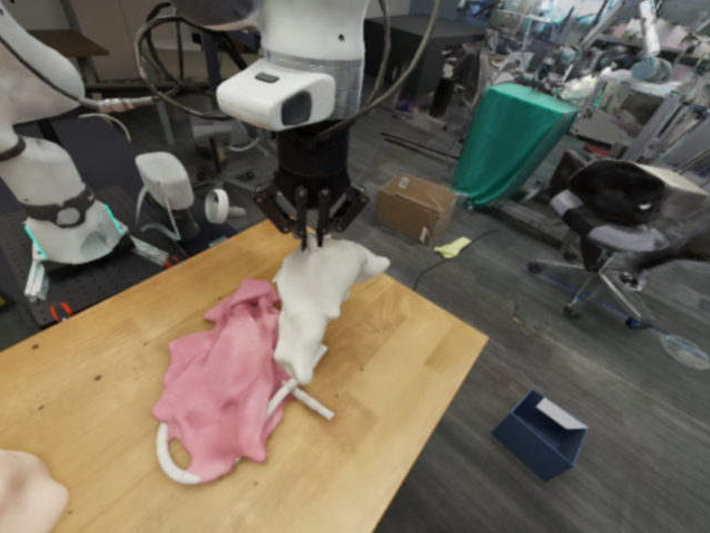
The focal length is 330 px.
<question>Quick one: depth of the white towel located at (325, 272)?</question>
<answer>0.411 m.</answer>
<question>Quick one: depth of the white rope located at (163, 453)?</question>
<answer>0.436 m.</answer>
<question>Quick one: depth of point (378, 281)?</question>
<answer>0.735 m.</answer>
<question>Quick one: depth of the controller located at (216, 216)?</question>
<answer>0.851 m.</answer>
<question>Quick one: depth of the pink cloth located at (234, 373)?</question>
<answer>0.505 m.</answer>
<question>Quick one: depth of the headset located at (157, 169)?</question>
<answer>0.724 m.</answer>
